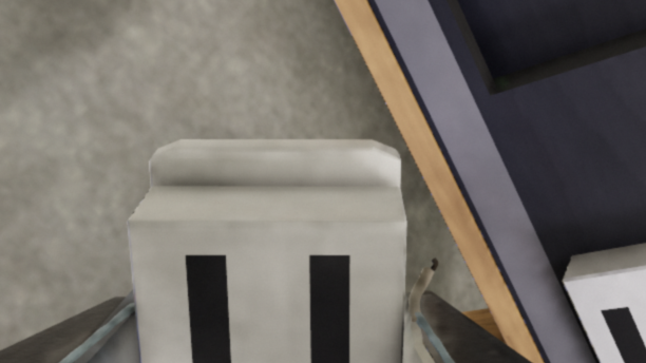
**Is it pixel (568, 135) or pixel (291, 63) that's farther from the camera?**
pixel (291, 63)

**distance from camera to pixel (12, 298) (millimetres)?**
around 113 mm

**Estimate the real-world distance between pixel (495, 217) and pixel (94, 70). [millimetres]**
around 63 mm

